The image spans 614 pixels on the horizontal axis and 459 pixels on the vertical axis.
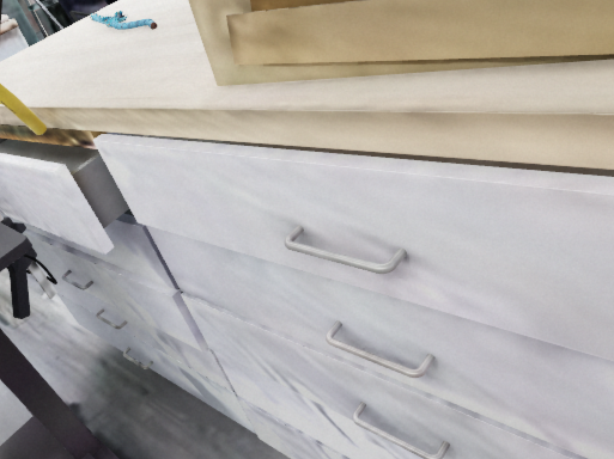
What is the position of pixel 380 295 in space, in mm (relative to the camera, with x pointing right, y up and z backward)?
(65, -64, -515)

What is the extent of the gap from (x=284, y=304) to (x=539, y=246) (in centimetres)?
33.8

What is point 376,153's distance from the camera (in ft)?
2.096

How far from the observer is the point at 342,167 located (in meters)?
0.422

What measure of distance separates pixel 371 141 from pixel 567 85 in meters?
0.126

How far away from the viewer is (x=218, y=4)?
0.478m

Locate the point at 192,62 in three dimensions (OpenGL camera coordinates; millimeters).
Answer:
(-149, 211, -649)

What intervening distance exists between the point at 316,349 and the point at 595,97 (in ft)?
1.428

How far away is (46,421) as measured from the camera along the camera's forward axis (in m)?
1.016

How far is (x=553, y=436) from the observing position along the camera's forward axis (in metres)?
0.495

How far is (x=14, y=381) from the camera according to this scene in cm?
94.9

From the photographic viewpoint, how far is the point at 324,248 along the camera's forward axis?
0.503 meters

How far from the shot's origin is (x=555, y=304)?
0.387 m

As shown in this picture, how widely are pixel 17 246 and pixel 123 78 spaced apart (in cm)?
27.8

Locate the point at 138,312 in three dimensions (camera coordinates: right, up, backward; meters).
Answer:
(-0.339, -0.165, -0.994)

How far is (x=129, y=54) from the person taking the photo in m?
0.811
